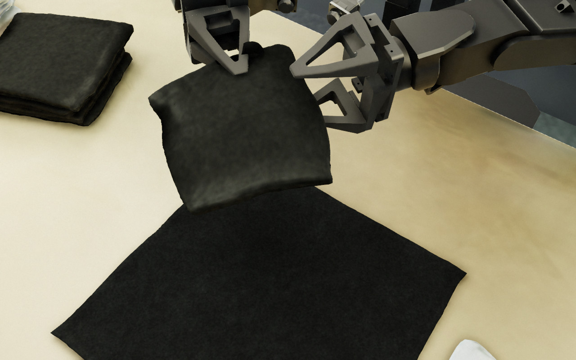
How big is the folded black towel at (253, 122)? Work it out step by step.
Physical span ≈ 15.8 cm
Endpoints: (163, 149), (318, 104)
Span in the image = √((318 - 163)² + (149 - 104)²) = 161 px
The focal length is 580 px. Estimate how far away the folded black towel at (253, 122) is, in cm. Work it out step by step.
Depth = focal length × physical span / span in the image = 580 × 15.8 / 161 = 56.9 cm
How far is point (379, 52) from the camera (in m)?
0.578
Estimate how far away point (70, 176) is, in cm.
70.6
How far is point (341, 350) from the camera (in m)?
0.574
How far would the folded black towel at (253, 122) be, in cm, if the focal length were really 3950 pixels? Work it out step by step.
Depth = focal length × physical span / span in the image = 3950 × 15.8 / 161 = 387.6 cm
